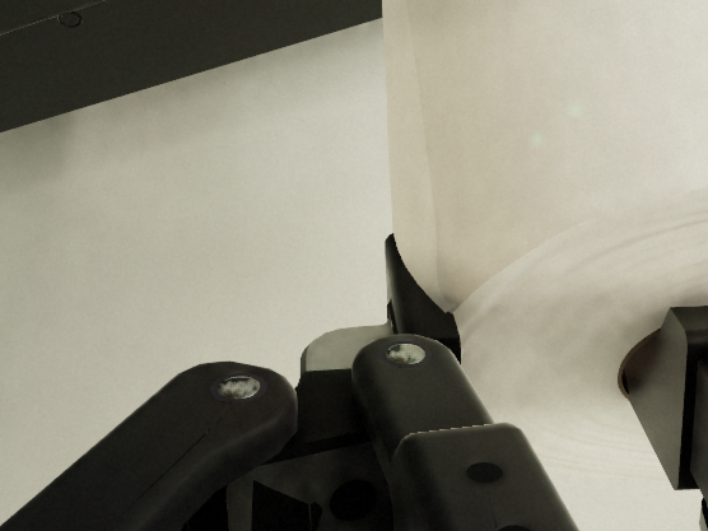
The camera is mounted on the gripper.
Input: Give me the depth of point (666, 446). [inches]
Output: 5.7 inches.
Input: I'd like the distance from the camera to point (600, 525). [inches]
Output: 18.1 inches.
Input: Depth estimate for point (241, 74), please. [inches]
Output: 25.4 inches.
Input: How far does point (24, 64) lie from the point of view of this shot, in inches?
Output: 22.4 inches.
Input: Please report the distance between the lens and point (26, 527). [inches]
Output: 3.9 inches.
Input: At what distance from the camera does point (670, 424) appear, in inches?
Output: 5.7 inches.
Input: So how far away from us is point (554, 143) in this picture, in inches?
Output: 5.2 inches.
